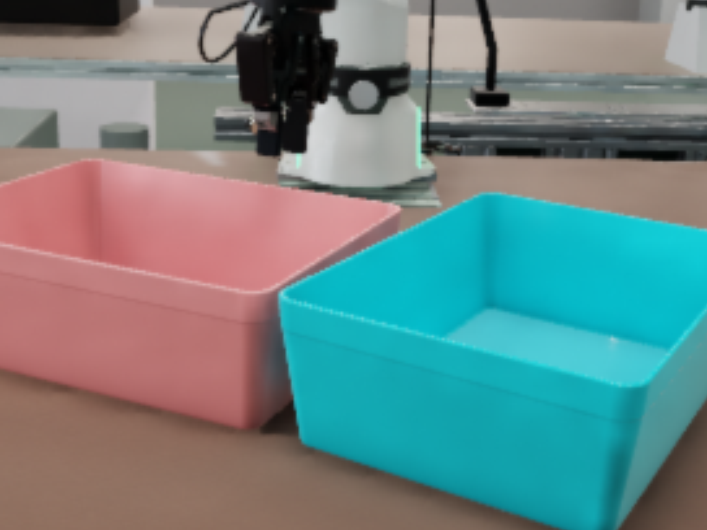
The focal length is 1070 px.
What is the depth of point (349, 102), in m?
1.244
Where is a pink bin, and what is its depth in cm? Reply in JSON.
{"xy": [45, 271], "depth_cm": 73.8}
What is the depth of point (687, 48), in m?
2.521
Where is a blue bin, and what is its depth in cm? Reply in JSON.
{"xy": [482, 313], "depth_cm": 93.6}
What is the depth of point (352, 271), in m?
0.751
